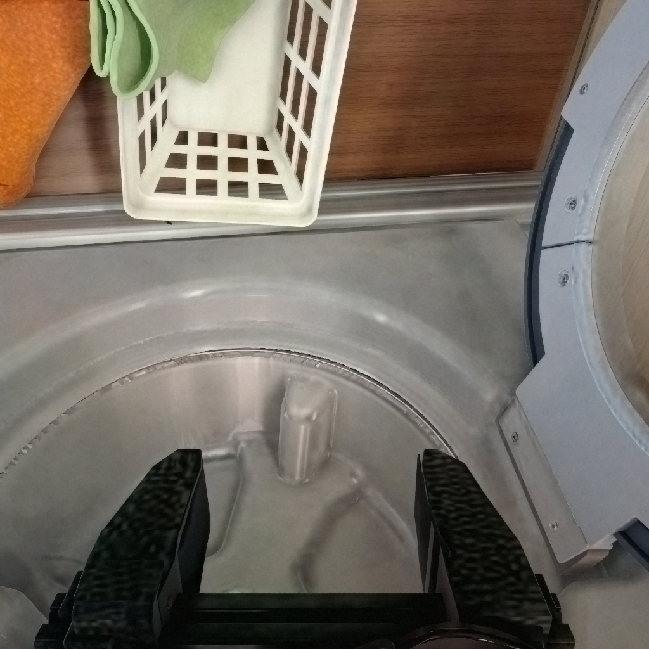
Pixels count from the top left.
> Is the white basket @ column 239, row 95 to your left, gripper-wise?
yep
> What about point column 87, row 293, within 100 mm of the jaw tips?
nope
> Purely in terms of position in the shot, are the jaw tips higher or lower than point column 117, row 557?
higher
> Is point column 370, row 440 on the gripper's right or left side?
right
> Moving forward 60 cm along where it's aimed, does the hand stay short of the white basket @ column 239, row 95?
nope
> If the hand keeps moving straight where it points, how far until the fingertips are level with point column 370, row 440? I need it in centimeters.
16.1 cm
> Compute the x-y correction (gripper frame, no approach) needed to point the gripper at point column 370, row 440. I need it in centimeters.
right: 2.9 cm, down: 10.0 cm
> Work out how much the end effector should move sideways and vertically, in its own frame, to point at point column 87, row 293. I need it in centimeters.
left: 12.2 cm, down: 1.4 cm
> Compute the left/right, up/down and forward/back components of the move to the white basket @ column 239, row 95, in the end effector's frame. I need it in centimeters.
left: 4.4 cm, up: 7.9 cm, forward: 23.3 cm
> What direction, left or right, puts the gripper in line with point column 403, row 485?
right
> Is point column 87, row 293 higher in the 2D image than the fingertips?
yep
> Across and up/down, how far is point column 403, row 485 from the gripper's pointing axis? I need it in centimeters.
right: 4.7 cm, down: 12.1 cm
